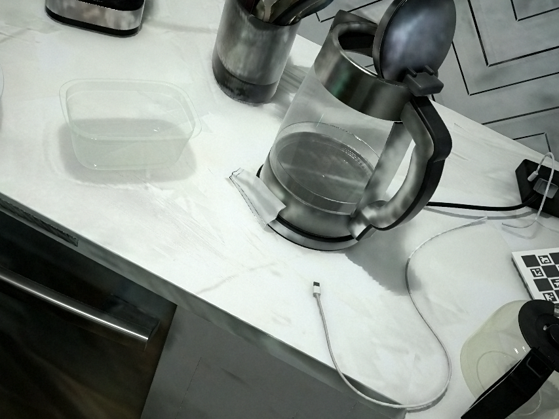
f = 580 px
Query: Could you figure out which of the coffee container near (520, 361) and the clear container near (128, 127) is farther away? Return JSON.
Result: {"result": "clear container"}
Query: What distance separates the clear container near (128, 127) from the coffee container near (520, 361), in metres? Return JSON.
Result: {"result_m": 0.532}
Query: Say whether the glass kettle near (331, 119) sits closer to the lens than point (461, 266) does. Return JSON.
Result: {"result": true}
Query: Point (384, 249) — depth, in metres? Return JSON.
Result: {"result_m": 0.750}
Query: What's the depth of the metal utensil pot near (237, 65) in this frame, in metres? Return JSON.
Result: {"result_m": 0.840}
Query: which is nearer, point (514, 371) or point (281, 249)
Return JSON.
Result: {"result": "point (514, 371)"}
